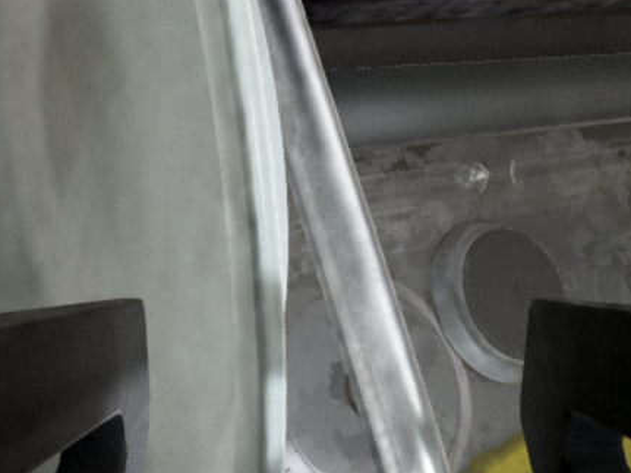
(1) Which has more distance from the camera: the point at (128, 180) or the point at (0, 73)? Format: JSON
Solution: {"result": "point at (0, 73)"}
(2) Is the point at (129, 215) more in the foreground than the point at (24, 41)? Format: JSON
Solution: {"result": true}
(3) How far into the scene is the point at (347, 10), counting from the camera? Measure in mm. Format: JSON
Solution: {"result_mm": 558}
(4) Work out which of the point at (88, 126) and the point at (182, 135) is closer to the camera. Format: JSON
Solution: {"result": "point at (182, 135)"}
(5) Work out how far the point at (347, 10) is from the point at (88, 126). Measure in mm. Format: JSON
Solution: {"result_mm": 381}
